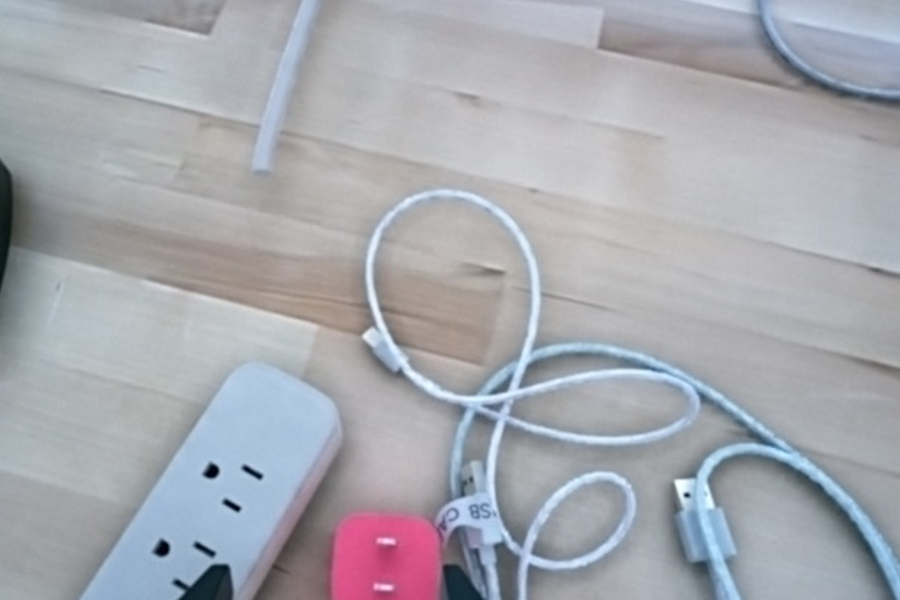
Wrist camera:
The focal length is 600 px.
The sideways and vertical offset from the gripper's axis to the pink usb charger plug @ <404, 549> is 1.8 cm right and 2.5 cm down.
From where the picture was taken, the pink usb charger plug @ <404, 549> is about 18.9 cm away.
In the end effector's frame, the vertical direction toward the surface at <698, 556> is down.
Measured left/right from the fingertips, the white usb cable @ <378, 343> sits 1.0 cm right.
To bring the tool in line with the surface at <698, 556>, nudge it right.
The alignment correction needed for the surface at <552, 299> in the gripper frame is 8.6 cm right and 2.1 cm up.
